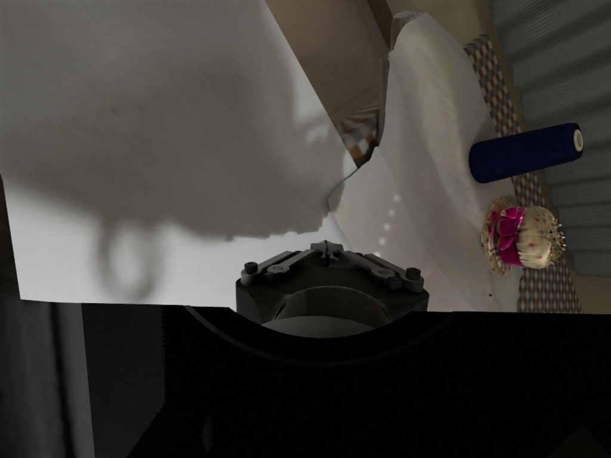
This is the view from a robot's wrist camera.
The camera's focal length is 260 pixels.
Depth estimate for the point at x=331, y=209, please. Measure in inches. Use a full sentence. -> In this image, the depth of the point at x=331, y=209 is roughly 10 in.
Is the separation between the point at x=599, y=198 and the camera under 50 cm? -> No.
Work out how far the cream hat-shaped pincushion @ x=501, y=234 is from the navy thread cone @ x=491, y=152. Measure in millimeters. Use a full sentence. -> From the cream hat-shaped pincushion @ x=501, y=234 to the navy thread cone @ x=491, y=152 it is 111 mm.
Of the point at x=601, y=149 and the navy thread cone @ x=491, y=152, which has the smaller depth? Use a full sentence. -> Checking the point at x=601, y=149 against the navy thread cone @ x=491, y=152, the one with less depth is the navy thread cone @ x=491, y=152.
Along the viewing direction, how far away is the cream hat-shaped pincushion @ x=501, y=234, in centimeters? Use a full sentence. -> From the viewpoint of this photo, the cream hat-shaped pincushion @ x=501, y=234 is 37 cm away.
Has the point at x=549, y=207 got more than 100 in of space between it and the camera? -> No.
